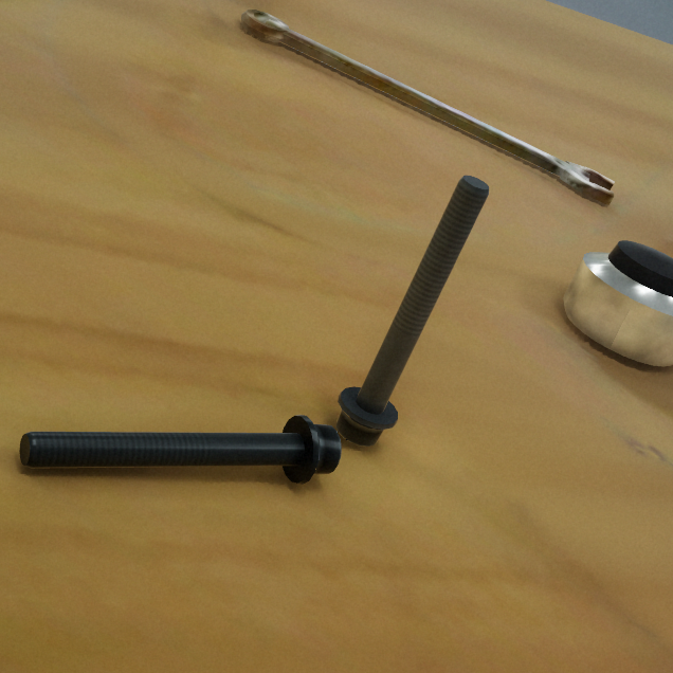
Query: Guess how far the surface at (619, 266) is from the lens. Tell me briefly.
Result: 13.4 in, roughly.
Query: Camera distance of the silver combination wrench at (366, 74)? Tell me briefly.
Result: Depth: 17.4 in.
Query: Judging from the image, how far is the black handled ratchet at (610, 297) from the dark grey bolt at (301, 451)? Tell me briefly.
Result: 5.1 in or so.
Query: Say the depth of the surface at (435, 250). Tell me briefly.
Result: The surface at (435, 250) sits about 9.3 in away.
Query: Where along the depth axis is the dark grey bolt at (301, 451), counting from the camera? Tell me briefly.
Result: Estimated at 9.1 in.
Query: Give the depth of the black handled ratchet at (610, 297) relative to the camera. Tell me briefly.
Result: Estimated at 13.2 in.
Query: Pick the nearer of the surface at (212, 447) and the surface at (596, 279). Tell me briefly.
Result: It looks like the surface at (212, 447) is nearer.
